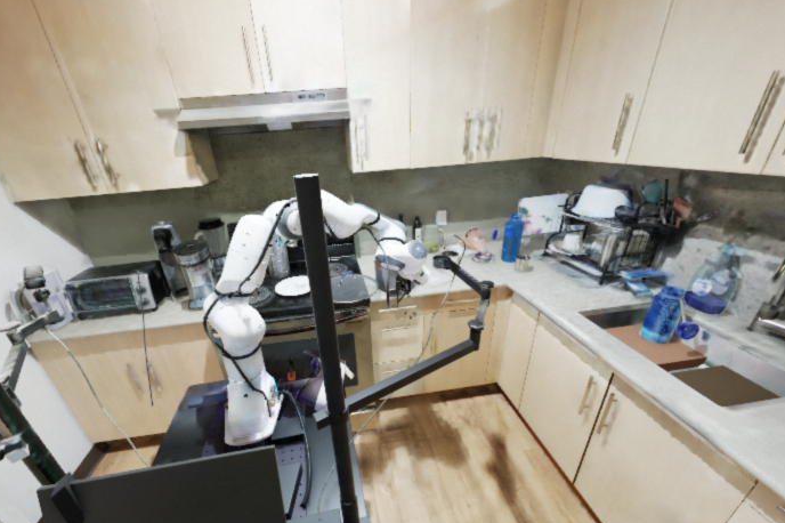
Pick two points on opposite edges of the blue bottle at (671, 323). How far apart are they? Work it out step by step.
Actual size ≈ 23.4 cm
Edge pixels: (664, 343), (684, 291)
Size in the image = √((684 − 664)² + (343 − 291)²) = 56 px
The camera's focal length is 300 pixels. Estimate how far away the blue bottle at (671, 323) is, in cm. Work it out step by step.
Distance from the camera = focal length × actual size ÷ size in the image = 300 × 23.4 ÷ 56 = 125.4 cm
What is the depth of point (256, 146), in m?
1.718
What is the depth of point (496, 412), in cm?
184.9
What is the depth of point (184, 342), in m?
1.518
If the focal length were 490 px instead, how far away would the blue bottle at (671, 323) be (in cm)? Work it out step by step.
Distance from the camera = focal length × actual size ÷ size in the image = 490 × 23.4 ÷ 56 = 204.8 cm
